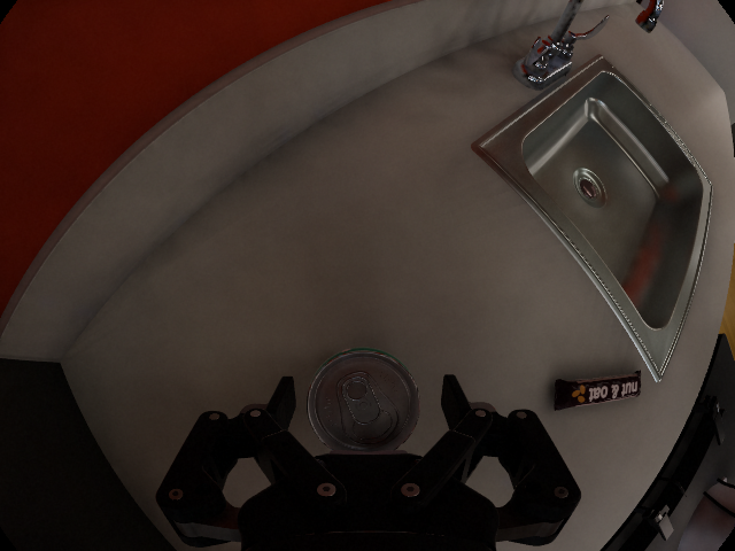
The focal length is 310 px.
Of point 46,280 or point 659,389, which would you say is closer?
point 46,280

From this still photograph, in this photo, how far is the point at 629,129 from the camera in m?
0.418

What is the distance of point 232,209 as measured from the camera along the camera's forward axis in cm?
26.9

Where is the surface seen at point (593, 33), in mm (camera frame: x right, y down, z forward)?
(369, -395, 291)

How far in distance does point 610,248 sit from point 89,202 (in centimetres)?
64.4

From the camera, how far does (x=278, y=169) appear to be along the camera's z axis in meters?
0.280

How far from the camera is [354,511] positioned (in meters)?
0.074

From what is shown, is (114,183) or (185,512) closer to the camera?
(185,512)

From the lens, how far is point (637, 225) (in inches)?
15.78

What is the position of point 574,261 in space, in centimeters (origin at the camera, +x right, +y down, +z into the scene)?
(21.3, -1.5, 26.6)

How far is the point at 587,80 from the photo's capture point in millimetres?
344

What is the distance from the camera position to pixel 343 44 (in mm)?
221

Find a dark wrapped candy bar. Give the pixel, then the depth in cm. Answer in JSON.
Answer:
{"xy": [617, 389], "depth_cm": 21.6}

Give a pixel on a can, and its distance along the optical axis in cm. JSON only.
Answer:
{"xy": [346, 394], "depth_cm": 13.8}

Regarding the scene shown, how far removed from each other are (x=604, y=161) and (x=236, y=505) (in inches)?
29.30

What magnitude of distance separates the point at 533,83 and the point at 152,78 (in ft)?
1.402

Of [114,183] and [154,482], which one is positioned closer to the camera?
[114,183]

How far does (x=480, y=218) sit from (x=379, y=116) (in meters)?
0.152

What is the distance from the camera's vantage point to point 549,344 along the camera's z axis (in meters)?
0.245
